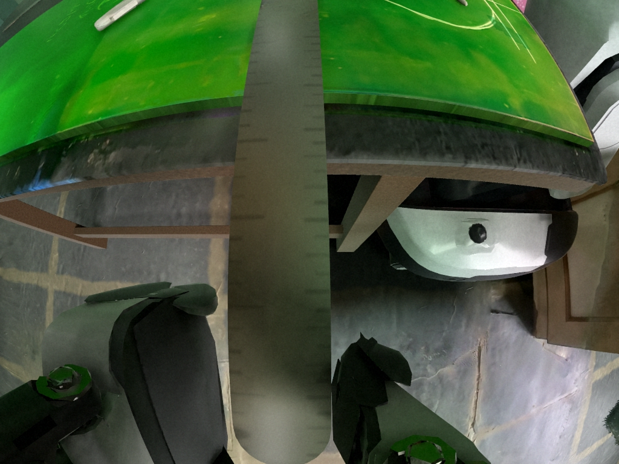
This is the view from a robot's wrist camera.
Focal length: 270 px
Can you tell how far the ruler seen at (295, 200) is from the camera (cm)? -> The camera is 7.8 centimetres from the ruler seen at (295, 200).
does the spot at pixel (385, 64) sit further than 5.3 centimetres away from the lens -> yes
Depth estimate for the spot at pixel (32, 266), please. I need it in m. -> That's 0.908 metres.
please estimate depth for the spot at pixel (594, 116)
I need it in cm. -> It's about 20.1 centimetres away.
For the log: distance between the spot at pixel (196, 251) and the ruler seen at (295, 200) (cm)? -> The distance is about 94.4 centimetres.
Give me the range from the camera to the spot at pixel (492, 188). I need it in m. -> Estimated at 0.621 metres.
